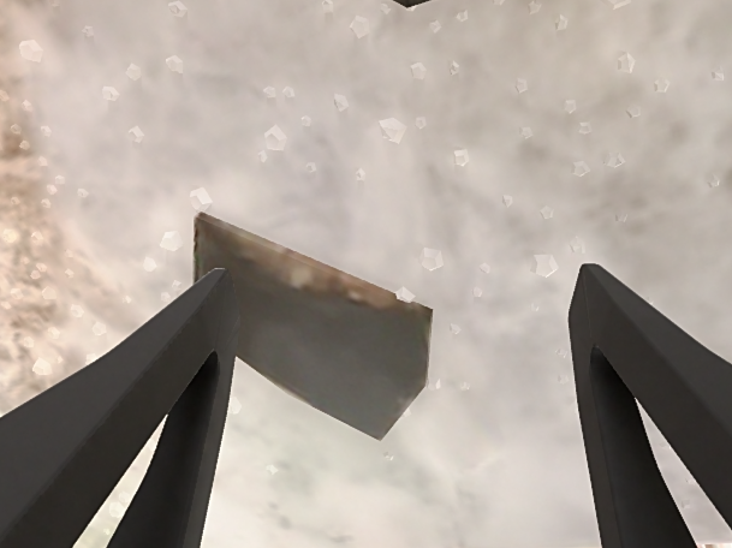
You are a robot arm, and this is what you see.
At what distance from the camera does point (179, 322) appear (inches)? Its depth is about 3.7 inches.
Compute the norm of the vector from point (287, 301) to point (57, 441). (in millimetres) Roughly 138 millimetres.
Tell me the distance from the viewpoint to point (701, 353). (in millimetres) Maybe 80 millimetres.
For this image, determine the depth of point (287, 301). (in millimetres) 207 millimetres, roughly.
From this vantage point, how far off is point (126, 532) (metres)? Roughly 0.101 metres.
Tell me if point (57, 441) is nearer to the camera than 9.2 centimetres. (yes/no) Yes.
